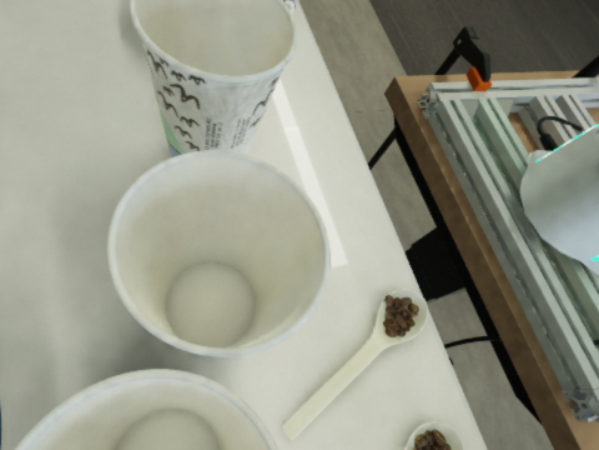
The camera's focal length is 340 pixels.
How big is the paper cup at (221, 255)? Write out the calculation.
Physical size ≈ 8.8 cm
Edges: (141, 175), (296, 331)
Size in the image = √((296 − 141)² + (331 − 175)²) = 220 px
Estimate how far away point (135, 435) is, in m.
0.192
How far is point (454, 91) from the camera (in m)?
0.548
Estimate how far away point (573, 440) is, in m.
0.410
